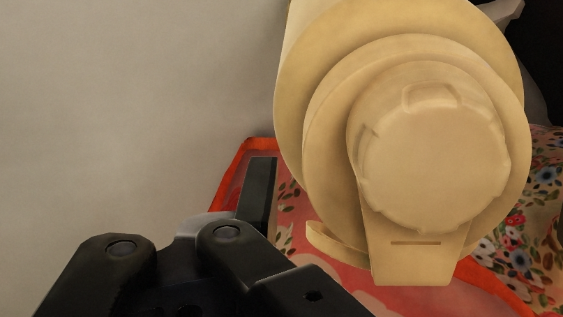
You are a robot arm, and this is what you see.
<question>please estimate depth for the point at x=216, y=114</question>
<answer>429 millimetres</answer>
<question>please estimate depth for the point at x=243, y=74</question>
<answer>417 millimetres</answer>
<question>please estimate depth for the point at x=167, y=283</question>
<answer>115 millimetres</answer>
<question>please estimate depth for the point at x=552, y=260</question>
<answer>279 millimetres</answer>
